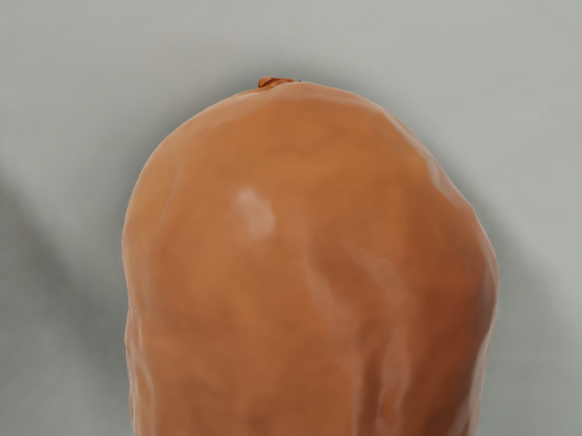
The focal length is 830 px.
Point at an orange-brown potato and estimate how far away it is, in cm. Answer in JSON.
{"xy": [254, 432], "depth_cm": 11.8}
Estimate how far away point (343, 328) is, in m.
0.115
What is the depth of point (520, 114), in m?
0.160
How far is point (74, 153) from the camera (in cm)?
16.4
